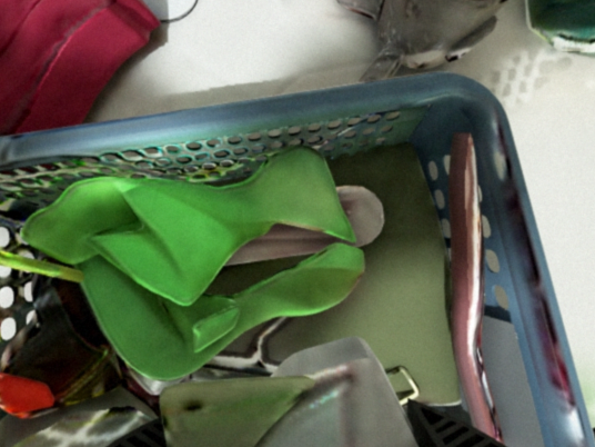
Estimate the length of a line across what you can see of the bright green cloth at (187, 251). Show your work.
Actual size ≈ 13.1 cm
Edges: (84, 301), (333, 182)
Apparent size = √((333 − 84)² + (301 − 182)²) = 276 px
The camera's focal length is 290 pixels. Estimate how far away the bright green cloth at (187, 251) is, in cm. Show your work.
Distance = focal length × actual size / apparent size = 290 × 13.1 / 276 = 13.8 cm
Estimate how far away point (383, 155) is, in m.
0.181
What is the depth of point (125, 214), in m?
0.134
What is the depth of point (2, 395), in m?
0.125
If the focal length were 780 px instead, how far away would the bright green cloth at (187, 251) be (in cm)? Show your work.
Distance = focal length × actual size / apparent size = 780 × 13.1 / 276 = 37.0 cm
